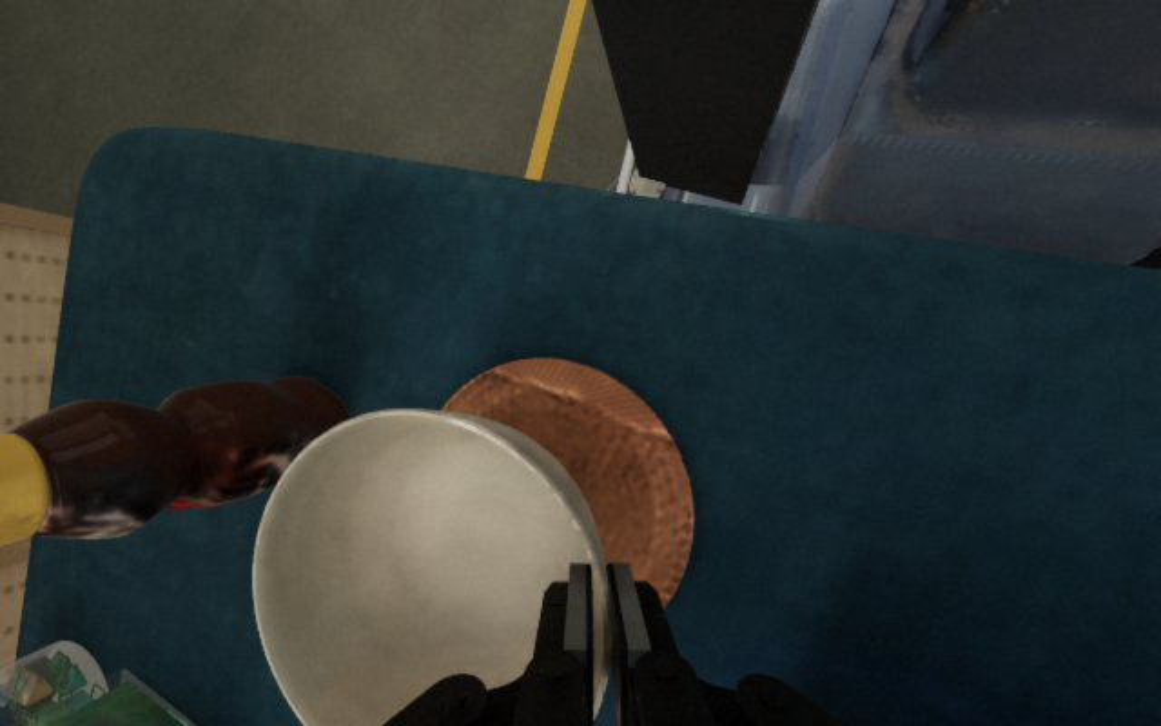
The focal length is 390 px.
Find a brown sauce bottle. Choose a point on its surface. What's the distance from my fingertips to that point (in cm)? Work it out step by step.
Where the fingertips would meet: pixel (600, 607), depth ≈ 11.4 cm
Brown sauce bottle: pixel (131, 481), depth ≈ 15.0 cm
Ahead = object depth - fingertip depth = 15.0 - 11.4 = 3.6 cm
Right of the fingertips ≈ -17.9 cm
Down from the fingertips ≈ -2.6 cm
Distance = √(ahead² + right² + down²) = √(3.6² + (-17.9)² + (-2.6)²) = 18.4 cm
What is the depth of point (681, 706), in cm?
6.9
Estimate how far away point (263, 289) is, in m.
0.261
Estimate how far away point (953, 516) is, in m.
0.162
